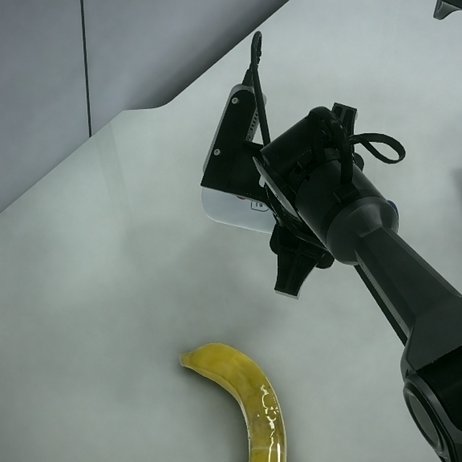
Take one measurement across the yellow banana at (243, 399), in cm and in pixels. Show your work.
Actual size: about 12.6 cm
Endpoints: (205, 344), (286, 459)
Apparent size = sqrt((286 - 205)^2 + (459 - 344)^2) = 141 px
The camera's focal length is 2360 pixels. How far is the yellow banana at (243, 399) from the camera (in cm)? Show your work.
Depth = focal length * actual size / apparent size = 2360 * 12.6 / 141 = 210.9 cm
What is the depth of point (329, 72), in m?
2.211
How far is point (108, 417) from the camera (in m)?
2.072
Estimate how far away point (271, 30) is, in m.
2.228
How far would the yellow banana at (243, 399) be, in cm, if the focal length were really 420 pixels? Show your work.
Depth = focal length * actual size / apparent size = 420 * 12.6 / 141 = 37.5 cm
